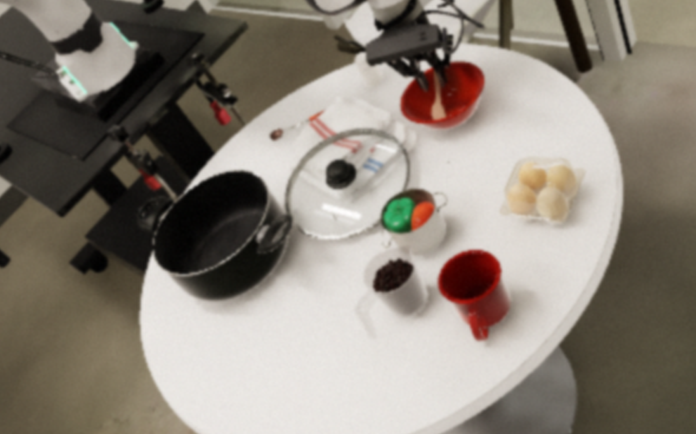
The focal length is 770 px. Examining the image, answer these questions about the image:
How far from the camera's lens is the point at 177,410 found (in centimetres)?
127.3

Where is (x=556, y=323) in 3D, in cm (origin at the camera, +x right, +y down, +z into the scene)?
(28.6, 14.7, 108.5)

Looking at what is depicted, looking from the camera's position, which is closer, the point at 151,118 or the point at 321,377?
the point at 321,377

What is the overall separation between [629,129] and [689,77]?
0.784 ft

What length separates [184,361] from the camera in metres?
1.338

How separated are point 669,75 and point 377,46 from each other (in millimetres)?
1327

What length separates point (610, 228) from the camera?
114.9cm

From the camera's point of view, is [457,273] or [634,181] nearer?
[457,273]

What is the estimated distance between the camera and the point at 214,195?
1.503 m

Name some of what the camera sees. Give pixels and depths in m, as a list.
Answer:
- measuring cup (405,295): 1.151 m
- red mug (479,309): 1.088 m
- steel container (427,235): 1.233 m
- white striped towels (374,118): 1.474 m
- black pot (229,219): 1.529 m
- glass lid (337,188): 1.389 m

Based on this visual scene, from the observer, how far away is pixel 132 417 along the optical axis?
2.314 metres

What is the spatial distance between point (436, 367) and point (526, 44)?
1790 millimetres

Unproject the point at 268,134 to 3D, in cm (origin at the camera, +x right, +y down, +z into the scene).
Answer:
(-17.5, -18.0, 167.1)

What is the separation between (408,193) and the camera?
4.209ft

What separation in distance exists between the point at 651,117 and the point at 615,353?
0.756 m

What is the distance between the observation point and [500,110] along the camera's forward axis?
1408 millimetres

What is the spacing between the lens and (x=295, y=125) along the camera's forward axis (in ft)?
5.407
